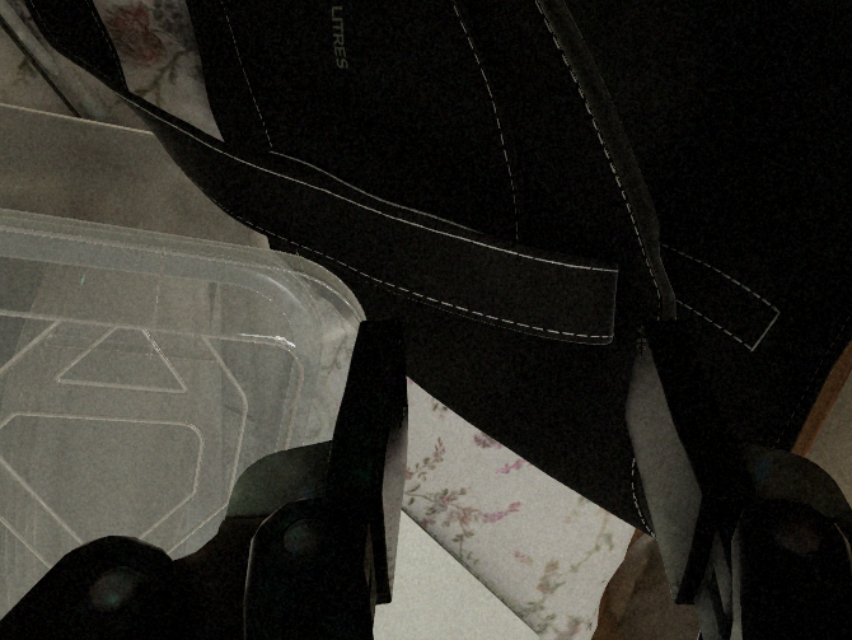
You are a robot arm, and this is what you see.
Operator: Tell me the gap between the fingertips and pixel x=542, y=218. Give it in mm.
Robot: 179 mm
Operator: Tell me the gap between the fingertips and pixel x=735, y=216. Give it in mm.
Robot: 313 mm
